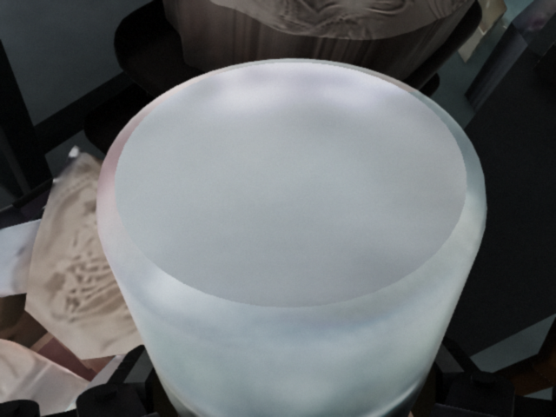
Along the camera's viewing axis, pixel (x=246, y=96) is 9 cm out.
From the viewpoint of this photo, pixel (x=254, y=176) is 8 cm away.
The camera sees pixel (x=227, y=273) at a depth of 7 cm.
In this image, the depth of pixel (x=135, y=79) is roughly 52 cm.
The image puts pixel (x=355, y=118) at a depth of 9 cm.
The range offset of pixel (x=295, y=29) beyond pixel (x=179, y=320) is 37 cm.
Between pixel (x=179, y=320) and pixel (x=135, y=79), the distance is 50 cm.
